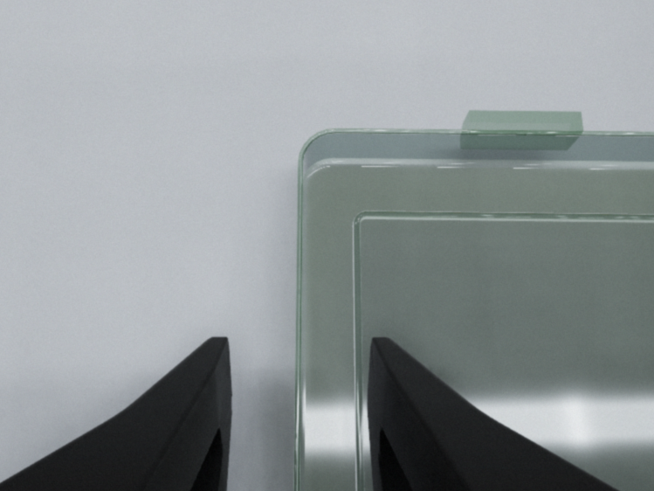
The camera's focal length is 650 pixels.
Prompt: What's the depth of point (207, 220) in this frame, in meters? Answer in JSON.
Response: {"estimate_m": 0.130}

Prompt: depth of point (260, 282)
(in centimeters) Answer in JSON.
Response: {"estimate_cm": 12.8}

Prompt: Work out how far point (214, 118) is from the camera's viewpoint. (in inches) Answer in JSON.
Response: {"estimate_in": 5.2}

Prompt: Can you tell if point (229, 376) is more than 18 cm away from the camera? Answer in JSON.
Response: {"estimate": false}

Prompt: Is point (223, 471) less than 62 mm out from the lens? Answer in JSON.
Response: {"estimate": false}

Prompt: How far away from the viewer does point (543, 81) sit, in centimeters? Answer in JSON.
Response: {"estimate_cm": 13.8}

